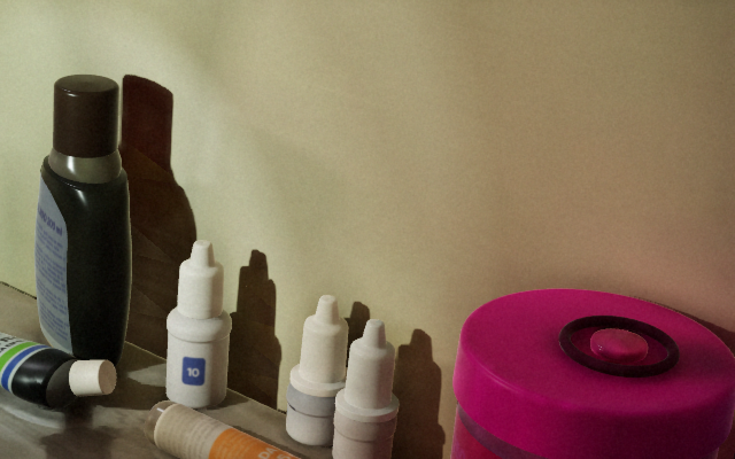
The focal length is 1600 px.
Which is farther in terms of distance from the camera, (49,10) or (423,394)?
(49,10)

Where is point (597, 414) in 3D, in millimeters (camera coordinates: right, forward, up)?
(70, 484, -56)

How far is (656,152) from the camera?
548 mm

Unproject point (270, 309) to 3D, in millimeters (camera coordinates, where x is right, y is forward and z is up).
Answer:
(-41, 676, -34)

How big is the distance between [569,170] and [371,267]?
0.340 feet

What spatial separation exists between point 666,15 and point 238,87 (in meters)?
0.20

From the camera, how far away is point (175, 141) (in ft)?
2.24

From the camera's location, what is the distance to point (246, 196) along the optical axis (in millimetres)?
667

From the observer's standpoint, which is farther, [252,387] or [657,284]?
[252,387]

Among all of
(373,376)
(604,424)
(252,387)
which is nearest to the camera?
(604,424)

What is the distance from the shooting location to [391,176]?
61.9cm

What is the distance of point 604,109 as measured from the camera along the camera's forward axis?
0.56m

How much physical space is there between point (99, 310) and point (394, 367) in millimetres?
128

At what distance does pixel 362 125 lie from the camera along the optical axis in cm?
62.1

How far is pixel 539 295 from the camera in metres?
0.56

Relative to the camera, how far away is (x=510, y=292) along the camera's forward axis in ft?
1.97

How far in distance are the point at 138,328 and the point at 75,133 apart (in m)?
0.12
